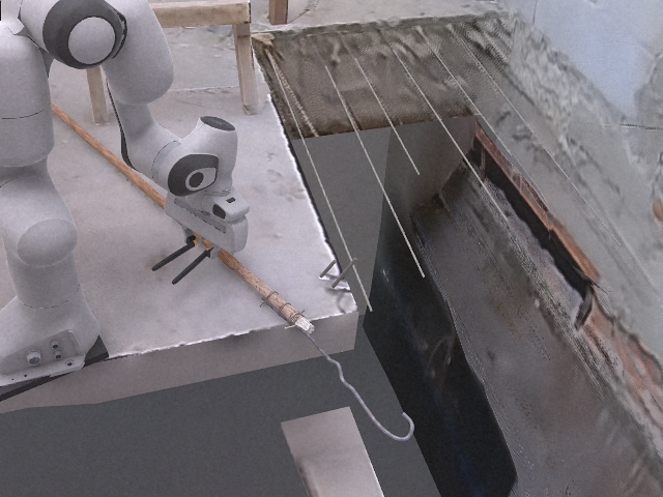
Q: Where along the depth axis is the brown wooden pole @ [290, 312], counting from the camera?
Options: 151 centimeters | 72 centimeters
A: 151 centimeters
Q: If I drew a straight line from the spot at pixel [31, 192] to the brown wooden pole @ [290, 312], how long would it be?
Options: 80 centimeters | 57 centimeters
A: 57 centimeters
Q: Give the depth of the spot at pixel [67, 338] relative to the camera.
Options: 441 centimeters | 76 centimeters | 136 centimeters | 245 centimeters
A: 136 centimeters
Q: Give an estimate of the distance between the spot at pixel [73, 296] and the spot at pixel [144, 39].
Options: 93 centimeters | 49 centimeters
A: 49 centimeters
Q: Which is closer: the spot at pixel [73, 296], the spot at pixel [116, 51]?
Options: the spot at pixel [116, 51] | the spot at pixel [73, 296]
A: the spot at pixel [116, 51]
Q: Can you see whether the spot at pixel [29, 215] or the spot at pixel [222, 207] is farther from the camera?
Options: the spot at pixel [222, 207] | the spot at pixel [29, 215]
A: the spot at pixel [222, 207]
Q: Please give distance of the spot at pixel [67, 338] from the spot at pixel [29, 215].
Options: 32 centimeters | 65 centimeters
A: 32 centimeters
